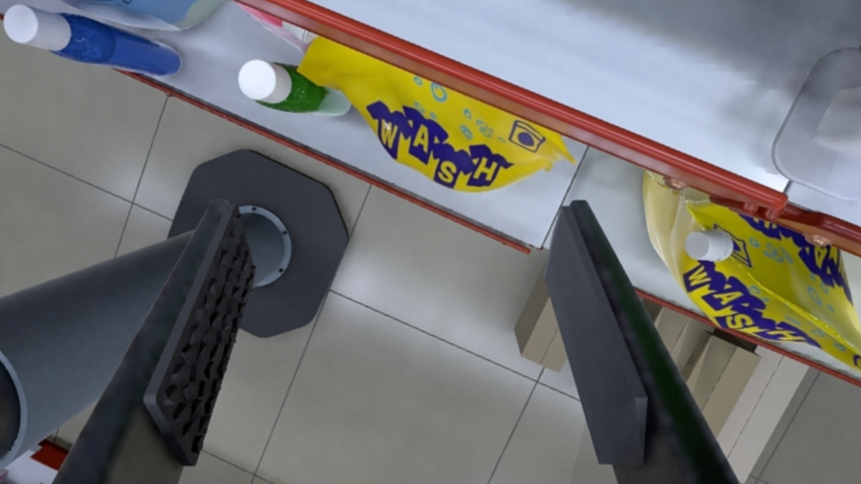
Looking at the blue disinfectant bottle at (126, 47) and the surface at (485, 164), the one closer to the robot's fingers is the surface at (485, 164).
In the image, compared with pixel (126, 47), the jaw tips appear lower.
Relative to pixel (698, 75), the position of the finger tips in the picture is lower.
